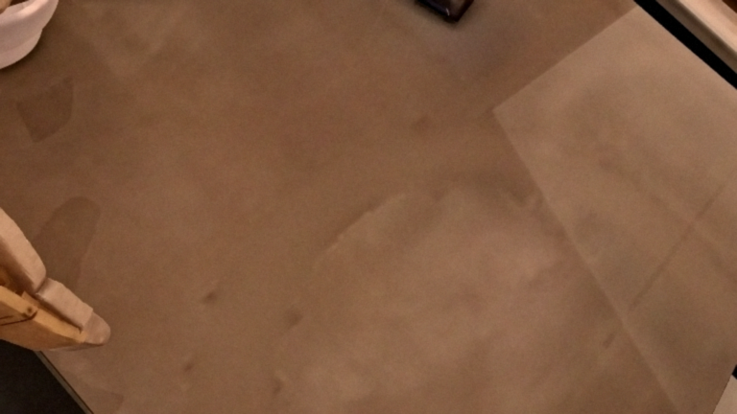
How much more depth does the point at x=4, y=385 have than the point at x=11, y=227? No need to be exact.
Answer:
11 inches
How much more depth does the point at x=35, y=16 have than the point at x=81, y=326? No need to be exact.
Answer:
4 inches
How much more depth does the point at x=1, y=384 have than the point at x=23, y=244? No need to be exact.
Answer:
11 inches
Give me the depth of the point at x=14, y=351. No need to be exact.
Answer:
21 inches
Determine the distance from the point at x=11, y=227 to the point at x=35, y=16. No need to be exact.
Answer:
8 inches
